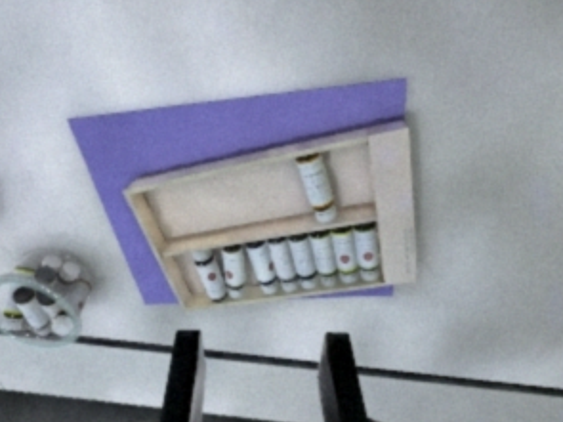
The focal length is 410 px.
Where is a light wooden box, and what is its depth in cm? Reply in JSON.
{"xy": [197, 224], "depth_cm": 47.1}
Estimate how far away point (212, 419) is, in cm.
73.7
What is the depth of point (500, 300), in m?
0.50
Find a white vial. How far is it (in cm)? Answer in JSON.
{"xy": [369, 237], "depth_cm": 43.0}
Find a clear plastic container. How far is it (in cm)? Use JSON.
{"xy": [60, 285], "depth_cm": 48.2}
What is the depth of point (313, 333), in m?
0.56
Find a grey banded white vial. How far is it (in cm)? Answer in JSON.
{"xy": [29, 300], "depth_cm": 47.6}
